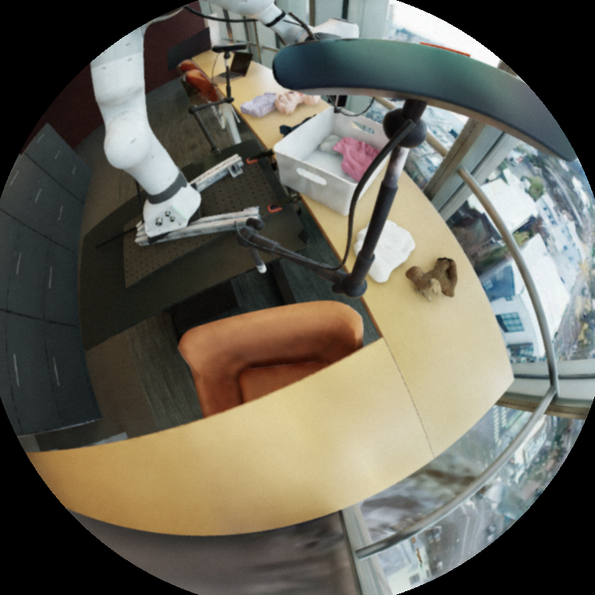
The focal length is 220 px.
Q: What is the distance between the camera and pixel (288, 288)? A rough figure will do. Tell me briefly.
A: Maybe 53 inches.
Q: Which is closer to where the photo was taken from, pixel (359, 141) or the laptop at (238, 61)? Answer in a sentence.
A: Pixel (359, 141) is in front.
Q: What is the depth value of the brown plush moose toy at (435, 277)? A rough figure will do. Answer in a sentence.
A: The camera is 21 inches from the brown plush moose toy at (435, 277).
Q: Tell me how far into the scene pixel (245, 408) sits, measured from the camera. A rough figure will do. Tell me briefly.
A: Somewhere near 21 inches.
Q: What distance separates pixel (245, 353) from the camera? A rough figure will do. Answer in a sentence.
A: The camera is 30 inches from pixel (245, 353).
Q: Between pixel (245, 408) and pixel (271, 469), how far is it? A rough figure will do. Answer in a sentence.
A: That's roughly 8 inches.
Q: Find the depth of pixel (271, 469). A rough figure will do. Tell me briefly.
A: 19 inches or so.
